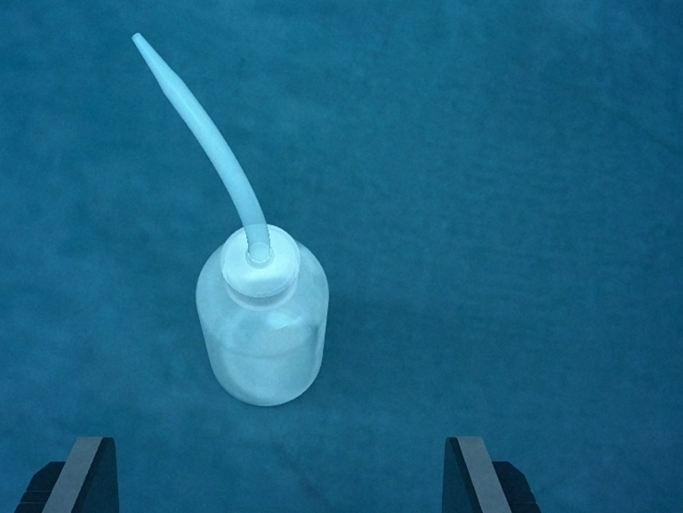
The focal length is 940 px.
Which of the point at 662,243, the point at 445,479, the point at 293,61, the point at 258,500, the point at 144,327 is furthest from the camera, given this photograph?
the point at 293,61

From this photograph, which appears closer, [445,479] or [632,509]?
[445,479]

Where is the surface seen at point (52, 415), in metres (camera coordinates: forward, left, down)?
(0.406, 0.126, 0.069)

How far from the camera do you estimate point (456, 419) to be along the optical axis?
1.364ft

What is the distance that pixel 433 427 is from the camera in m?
0.414

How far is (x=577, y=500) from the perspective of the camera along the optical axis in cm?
40.4

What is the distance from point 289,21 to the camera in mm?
497

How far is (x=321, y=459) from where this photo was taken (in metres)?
0.405

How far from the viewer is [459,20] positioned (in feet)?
1.650

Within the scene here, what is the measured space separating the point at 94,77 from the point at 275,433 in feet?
0.676

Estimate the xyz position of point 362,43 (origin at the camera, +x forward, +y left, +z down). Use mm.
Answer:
(494, -11, -111)

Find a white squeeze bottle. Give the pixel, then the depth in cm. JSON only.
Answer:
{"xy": [251, 295], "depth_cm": 32.0}

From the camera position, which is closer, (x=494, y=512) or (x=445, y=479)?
(x=494, y=512)

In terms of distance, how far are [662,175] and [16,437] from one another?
1.073ft

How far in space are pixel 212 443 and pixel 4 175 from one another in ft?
0.553

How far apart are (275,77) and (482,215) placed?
12.7 cm

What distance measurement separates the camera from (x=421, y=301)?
437 millimetres

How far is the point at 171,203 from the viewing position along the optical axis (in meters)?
0.451
